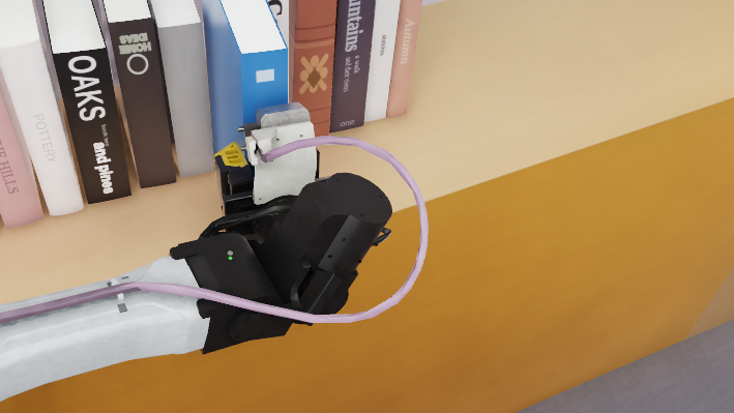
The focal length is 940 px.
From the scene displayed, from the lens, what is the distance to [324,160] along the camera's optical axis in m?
1.10

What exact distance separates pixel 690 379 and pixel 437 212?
1.02m

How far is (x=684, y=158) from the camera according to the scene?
1.29 metres

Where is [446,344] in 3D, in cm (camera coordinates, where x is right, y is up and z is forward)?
(11.9, -20.6, 140.2)

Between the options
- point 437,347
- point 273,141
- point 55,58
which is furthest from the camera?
point 437,347

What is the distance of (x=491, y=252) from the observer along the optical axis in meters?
1.24

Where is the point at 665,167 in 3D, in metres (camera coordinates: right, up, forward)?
(0.409, 0.054, 1.285)

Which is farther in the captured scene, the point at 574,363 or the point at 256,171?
the point at 574,363

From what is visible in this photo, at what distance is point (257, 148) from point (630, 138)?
58.5cm

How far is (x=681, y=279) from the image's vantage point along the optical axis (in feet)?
5.43

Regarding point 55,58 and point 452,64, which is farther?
point 452,64

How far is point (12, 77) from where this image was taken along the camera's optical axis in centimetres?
86.2

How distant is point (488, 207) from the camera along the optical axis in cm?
114.7

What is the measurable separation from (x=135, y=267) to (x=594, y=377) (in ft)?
3.76

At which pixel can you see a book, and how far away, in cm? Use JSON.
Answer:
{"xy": [8, 25], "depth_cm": 85.6}

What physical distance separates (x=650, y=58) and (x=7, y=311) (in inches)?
36.16

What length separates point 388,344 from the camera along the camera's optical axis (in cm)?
131.1

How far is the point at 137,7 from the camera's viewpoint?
2.900 ft
